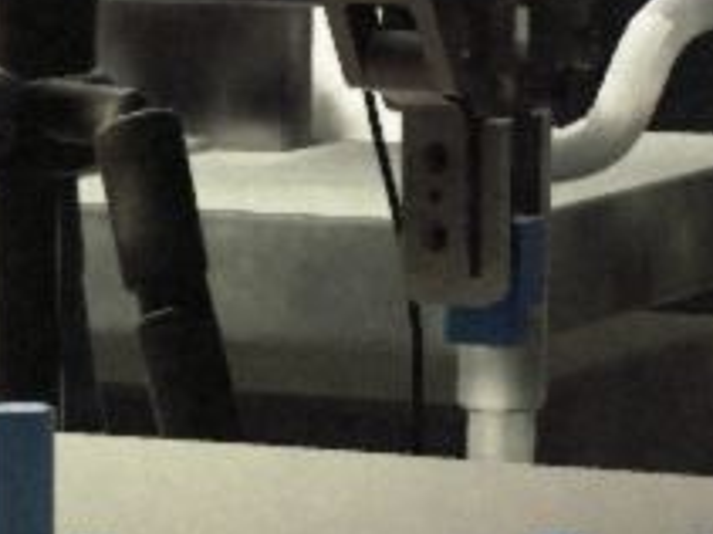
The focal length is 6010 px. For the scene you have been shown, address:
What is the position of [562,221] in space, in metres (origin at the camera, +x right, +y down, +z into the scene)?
(0.088, -0.020, 2.580)

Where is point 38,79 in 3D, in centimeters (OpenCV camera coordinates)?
(-9.5, -5.6, 180.3)

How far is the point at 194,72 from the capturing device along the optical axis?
9.288 ft

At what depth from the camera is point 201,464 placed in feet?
5.27

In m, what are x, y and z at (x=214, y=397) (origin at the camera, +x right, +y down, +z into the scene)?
(-0.042, 0.038, 1.763)

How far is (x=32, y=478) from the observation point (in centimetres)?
130.2

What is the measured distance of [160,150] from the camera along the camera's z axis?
5.827 feet

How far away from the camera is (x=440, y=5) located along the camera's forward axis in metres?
1.17

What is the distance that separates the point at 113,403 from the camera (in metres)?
2.62

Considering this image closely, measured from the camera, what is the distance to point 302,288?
100.28 inches

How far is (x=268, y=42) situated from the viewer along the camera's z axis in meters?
2.81

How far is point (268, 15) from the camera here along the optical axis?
2813mm
